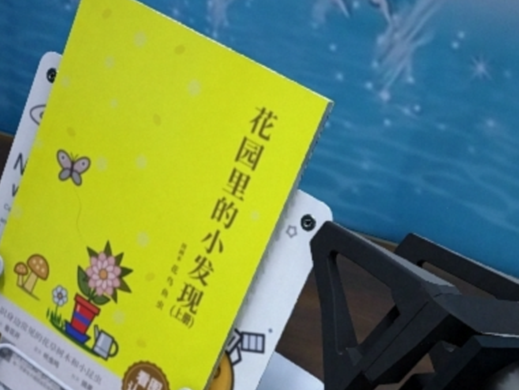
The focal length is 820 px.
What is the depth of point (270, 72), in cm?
41.6
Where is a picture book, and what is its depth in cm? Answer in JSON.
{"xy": [195, 122], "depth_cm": 43.5}
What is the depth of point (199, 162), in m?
0.44
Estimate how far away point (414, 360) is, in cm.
32.6
